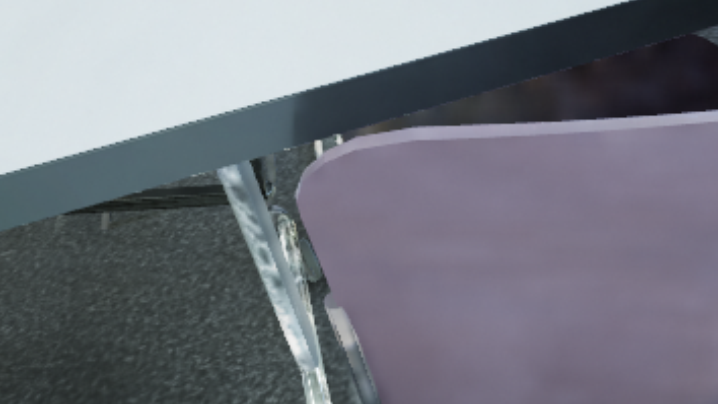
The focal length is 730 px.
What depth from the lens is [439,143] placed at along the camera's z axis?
22.2 centimetres

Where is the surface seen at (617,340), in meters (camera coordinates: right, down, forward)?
(0.115, 0.061, 0.319)

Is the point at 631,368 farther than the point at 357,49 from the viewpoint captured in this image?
Yes

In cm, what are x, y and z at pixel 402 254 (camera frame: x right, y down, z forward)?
(1.7, 2.0, 28.7)

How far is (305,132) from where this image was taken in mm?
308

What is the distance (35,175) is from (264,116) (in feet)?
0.296

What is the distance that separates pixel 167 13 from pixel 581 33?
208 mm

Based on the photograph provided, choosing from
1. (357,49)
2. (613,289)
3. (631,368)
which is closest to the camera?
(613,289)

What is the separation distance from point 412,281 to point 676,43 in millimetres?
625

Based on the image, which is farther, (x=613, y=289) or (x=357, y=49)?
(x=357, y=49)

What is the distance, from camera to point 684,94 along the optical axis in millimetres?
711

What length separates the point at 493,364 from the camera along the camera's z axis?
348 mm

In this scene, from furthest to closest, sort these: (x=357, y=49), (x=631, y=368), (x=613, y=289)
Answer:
(x=631, y=368) → (x=357, y=49) → (x=613, y=289)

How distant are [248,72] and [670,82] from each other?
563mm

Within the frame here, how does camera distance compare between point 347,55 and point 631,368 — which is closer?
point 347,55

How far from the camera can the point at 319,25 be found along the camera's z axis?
1.099 ft

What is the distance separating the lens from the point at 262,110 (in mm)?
297

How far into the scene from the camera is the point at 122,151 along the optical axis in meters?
0.296

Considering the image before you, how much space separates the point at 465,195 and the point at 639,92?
568mm

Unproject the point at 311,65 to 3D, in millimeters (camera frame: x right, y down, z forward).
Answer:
(-20, -58, 309)

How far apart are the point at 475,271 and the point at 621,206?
0.072 metres

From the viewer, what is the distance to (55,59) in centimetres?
35.9

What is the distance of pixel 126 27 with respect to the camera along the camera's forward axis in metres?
0.372
